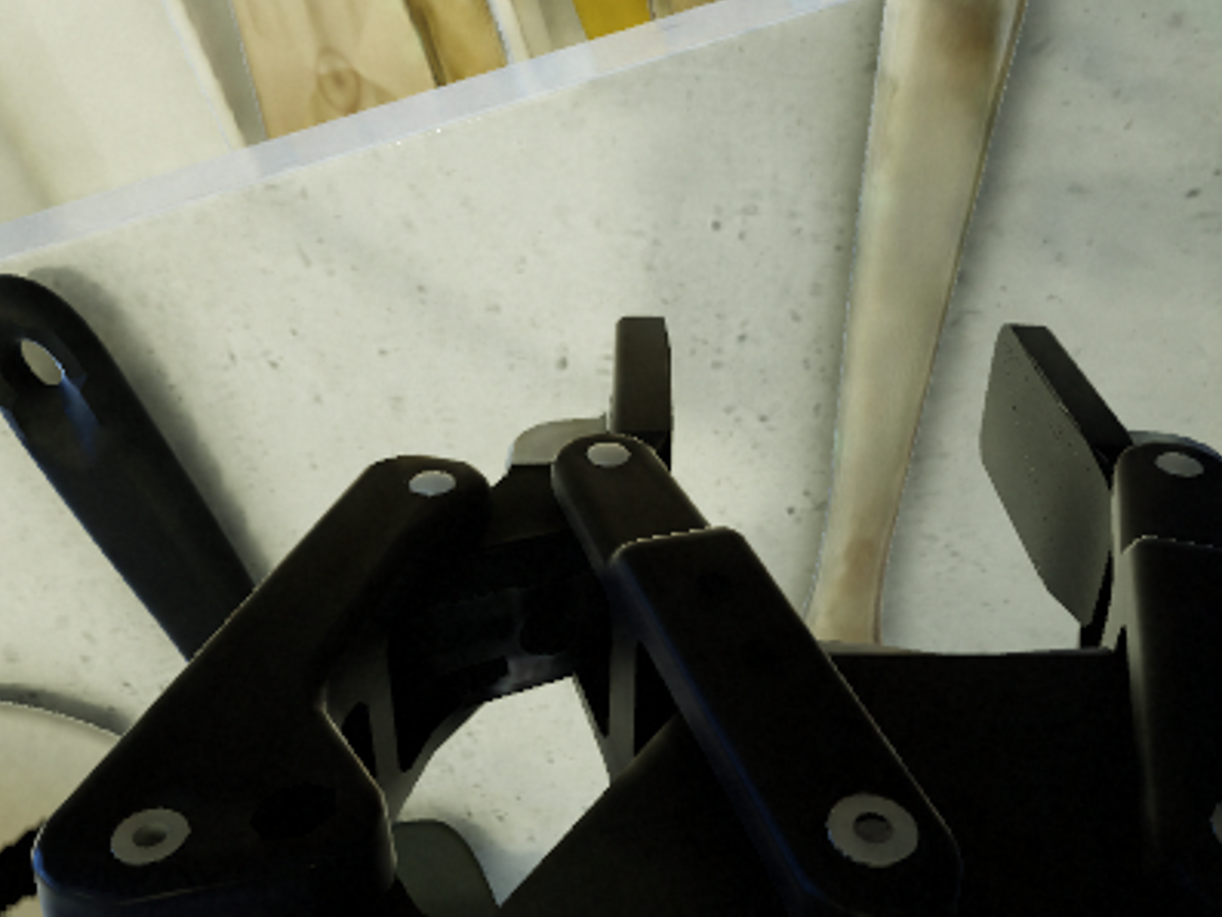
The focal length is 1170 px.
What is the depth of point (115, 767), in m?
0.084
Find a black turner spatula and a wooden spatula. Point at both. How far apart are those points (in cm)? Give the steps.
Black turner spatula: at (152, 536), depth ≈ 27.3 cm
Wooden spatula: at (888, 327), depth ≈ 26.9 cm
Offset in the image plane ≈ 17.7 cm
Depth offset = 27.3 − 26.9 = 0.4 cm
Total distance = √(offset in the image plane² + depth offset²) = √(17.7² + 0.4²) = 17.7 cm
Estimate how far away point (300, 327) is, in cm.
27.3
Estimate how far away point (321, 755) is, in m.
0.086
